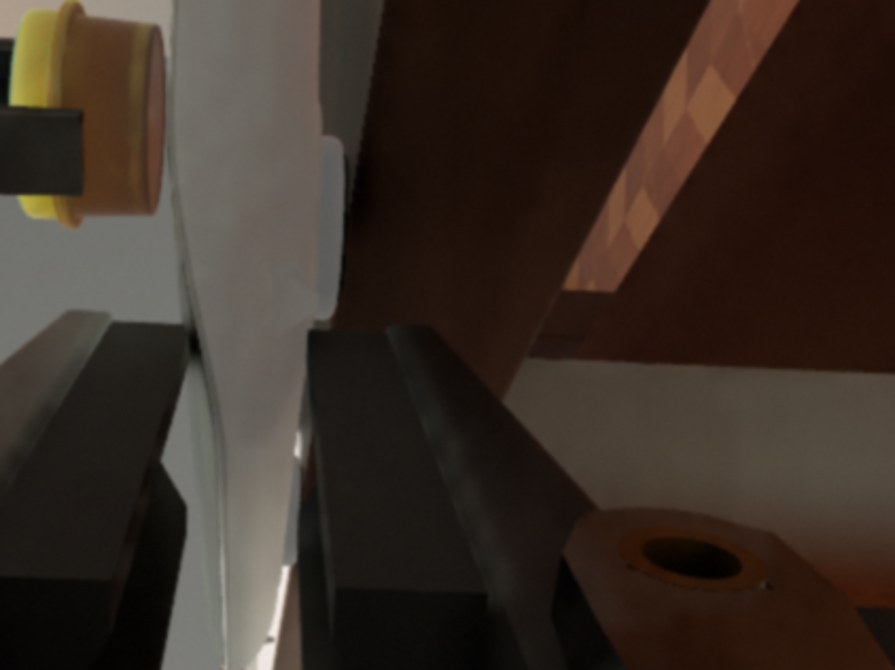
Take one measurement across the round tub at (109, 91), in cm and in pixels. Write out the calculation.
True size ≈ 6.0 cm
Opposite edges: (109, 19), (109, 216)
Size in pixels = 216 - 19 = 197 px
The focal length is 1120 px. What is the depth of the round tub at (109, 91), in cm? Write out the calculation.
Depth = focal length * true size / size in pixels = 1120 * 6.0 / 197 = 34.1 cm
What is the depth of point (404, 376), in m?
0.092
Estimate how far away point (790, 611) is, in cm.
4.2
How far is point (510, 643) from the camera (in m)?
0.050
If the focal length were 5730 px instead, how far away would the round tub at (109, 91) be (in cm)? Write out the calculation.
Depth = focal length * true size / size in pixels = 5730 * 6.0 / 197 = 174.5 cm
